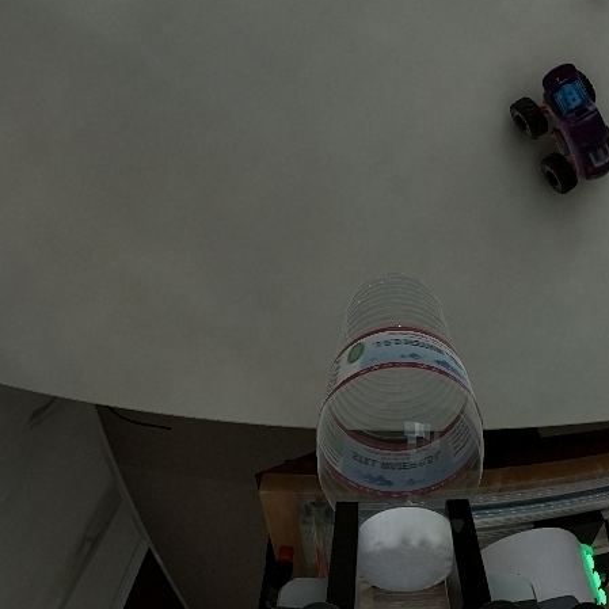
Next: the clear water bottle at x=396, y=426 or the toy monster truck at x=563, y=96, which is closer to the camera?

the clear water bottle

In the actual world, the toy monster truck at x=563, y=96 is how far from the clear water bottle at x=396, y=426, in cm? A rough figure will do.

about 20cm

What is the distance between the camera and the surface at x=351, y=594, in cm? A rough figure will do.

about 9cm

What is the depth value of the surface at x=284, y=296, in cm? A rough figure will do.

about 31cm

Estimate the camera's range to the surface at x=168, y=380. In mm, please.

about 350mm

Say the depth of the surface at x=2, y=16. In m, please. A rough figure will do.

about 0.25m

